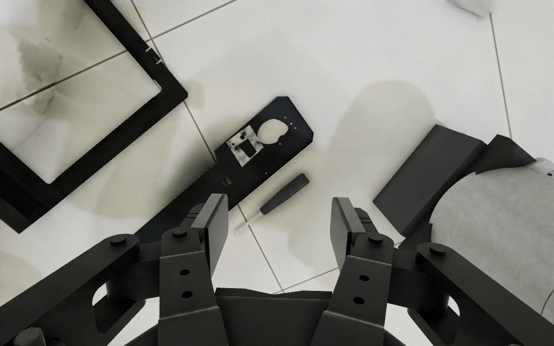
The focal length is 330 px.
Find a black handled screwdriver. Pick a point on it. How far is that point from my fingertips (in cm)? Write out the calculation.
Where the fingertips would meet: pixel (278, 217), depth: about 15.3 cm
Black handled screwdriver: pixel (273, 205), depth: about 46.2 cm
Ahead = object depth - fingertip depth = 46.2 - 15.3 = 30.9 cm
Right of the fingertips: about -0.6 cm
Down from the fingertips: about 2.4 cm
Total distance = sqrt(ahead^2 + right^2 + down^2) = sqrt(30.9^2 + (-0.6)^2 + 2.4^2) = 31.0 cm
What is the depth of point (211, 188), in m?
0.463
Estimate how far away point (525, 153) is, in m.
0.357
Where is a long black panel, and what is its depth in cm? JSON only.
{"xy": [244, 157], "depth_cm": 45.0}
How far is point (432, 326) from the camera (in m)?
0.100
